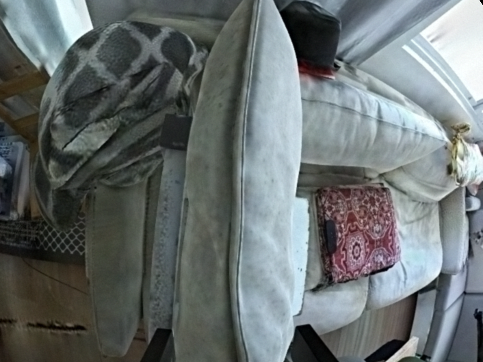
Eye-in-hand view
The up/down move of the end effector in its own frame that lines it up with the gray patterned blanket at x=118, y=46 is 34.1 centimetres up.
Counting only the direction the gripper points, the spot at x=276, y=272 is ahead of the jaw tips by 4.4 centimetres.
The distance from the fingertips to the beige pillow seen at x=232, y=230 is 5.6 centimetres.
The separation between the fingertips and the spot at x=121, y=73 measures 40.8 centimetres.
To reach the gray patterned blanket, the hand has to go left.
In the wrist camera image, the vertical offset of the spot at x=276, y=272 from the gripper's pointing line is 2.1 centimetres up.
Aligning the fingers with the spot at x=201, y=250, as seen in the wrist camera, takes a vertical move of 3.8 centimetres up.
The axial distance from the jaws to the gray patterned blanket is 20.9 centimetres.
